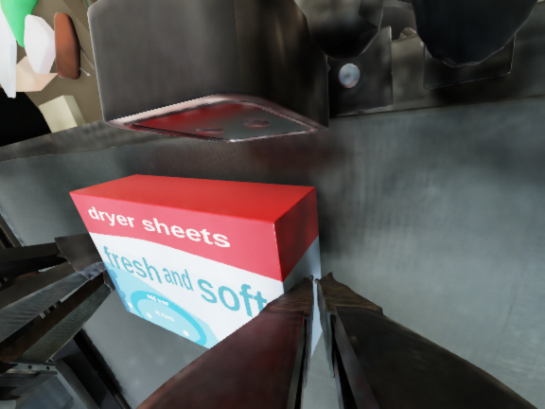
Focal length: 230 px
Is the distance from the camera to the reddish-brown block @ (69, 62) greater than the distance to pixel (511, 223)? Yep
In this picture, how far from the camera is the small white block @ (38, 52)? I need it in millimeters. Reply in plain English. Along the camera's viewing axis, the small white block @ (38, 52) is 343 millimeters out.
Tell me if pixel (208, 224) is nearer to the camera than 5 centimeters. Nope
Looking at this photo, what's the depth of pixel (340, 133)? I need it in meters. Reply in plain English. Pixel (340, 133) is at a depth of 0.08 meters.
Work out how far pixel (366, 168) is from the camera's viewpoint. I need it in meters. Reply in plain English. From the lens, pixel (366, 168) is about 0.08 meters away.
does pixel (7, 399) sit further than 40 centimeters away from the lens Nope
